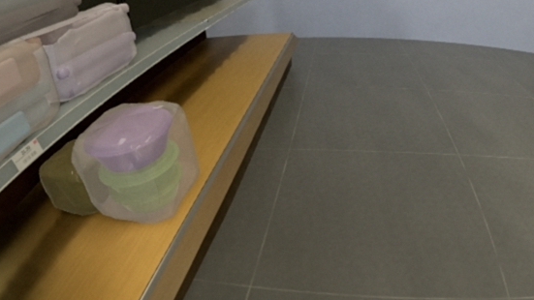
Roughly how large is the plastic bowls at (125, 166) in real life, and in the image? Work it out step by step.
Actual size ≈ 23.9 cm
Opposite edges: (81, 178), (194, 149)
Size in pixels = √((194 − 81)² + (178 − 149)²) = 117 px
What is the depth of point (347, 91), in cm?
158.8
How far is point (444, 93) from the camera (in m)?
1.454
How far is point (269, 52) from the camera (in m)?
1.591
